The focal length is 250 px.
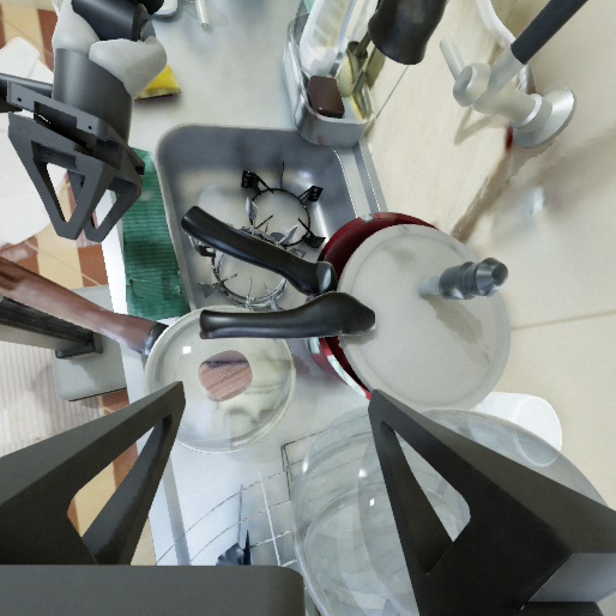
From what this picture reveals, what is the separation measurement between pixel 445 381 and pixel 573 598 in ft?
0.900

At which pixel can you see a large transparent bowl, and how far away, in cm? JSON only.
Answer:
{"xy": [322, 512], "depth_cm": 21.9}

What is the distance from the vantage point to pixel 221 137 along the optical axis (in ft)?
1.706

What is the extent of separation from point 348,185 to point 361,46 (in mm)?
223

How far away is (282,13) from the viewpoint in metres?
0.644

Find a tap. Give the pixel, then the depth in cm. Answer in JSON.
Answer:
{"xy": [523, 113], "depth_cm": 30.3}

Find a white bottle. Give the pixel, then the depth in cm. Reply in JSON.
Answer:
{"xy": [312, 52], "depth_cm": 51.9}

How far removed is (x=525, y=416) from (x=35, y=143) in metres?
0.547

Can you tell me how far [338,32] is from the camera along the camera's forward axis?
0.495 metres

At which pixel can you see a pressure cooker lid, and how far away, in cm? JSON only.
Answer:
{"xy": [391, 336], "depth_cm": 29.1}

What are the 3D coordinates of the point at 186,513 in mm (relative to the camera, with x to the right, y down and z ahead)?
(-175, 296, 302)

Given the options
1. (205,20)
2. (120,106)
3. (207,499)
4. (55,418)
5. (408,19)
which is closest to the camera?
(408,19)

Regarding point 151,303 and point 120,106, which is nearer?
point 120,106

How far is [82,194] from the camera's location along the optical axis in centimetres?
21.6

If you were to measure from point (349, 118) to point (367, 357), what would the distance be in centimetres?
52.8

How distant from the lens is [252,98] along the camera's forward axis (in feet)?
1.793

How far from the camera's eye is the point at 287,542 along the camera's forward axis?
33.5 cm

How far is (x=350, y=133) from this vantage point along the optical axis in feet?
1.877

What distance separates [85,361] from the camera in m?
0.931

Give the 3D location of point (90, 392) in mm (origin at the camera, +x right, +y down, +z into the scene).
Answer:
(-911, 365, 914)

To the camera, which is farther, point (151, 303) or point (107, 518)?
point (151, 303)
